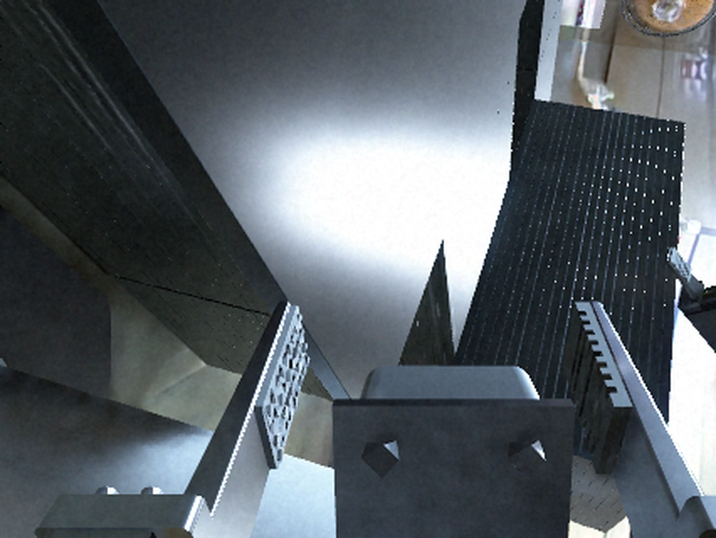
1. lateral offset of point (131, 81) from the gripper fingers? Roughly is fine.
left by 3in
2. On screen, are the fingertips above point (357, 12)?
no
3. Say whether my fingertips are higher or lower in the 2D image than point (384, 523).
higher
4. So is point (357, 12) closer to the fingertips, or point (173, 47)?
point (173, 47)
